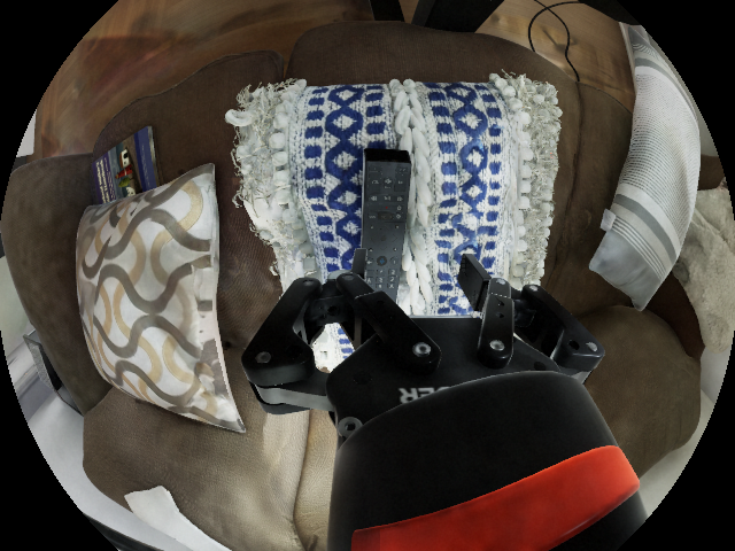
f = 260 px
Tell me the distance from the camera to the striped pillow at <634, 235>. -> I'd estimate 27.3 centimeters.
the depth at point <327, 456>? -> Maybe 34.1 centimeters.
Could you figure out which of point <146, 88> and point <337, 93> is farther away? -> point <146, 88>
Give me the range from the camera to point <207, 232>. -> Close to 33.0 centimeters.
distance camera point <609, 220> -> 30.7 centimeters from the camera.
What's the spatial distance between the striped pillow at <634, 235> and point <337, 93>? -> Around 52.8 centimeters, point to point.
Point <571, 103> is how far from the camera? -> Roughly 29.4 centimeters.
